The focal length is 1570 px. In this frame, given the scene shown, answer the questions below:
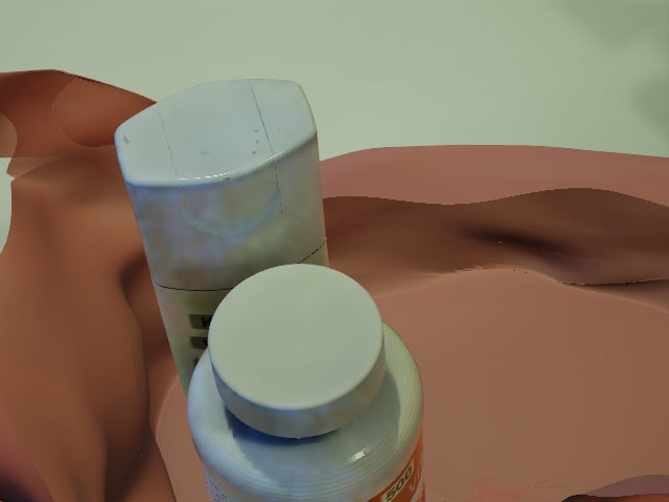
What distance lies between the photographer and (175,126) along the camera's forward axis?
0.363 m

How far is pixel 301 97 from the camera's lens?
36.5cm

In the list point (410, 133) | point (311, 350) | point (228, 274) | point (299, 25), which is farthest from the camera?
point (299, 25)

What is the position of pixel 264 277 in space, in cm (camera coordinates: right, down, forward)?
(-1.6, 0.6, 35.8)

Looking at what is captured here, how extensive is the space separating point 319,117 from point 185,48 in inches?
2.31

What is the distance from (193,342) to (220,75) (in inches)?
6.15

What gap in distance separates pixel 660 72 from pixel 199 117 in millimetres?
216

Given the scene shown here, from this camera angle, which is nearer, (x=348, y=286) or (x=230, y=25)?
(x=348, y=286)

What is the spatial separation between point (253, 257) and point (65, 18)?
0.215m

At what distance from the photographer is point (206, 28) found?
552mm

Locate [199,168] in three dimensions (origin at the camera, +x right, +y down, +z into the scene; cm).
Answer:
(-3.1, -1.9, 35.4)

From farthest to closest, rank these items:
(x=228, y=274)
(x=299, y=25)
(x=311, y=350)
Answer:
(x=299, y=25) → (x=228, y=274) → (x=311, y=350)

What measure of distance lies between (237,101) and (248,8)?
198mm

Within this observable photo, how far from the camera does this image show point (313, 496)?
0.352m

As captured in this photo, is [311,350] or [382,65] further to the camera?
[382,65]

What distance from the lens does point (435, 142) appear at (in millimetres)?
513

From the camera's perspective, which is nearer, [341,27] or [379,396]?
[379,396]

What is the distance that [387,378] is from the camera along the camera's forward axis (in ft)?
1.190

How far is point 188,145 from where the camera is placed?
35.9cm

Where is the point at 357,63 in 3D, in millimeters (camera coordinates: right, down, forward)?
(8, -64, 537)

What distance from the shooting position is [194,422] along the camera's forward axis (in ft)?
1.193

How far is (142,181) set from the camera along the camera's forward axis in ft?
1.161

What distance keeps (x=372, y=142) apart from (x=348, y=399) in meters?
0.187
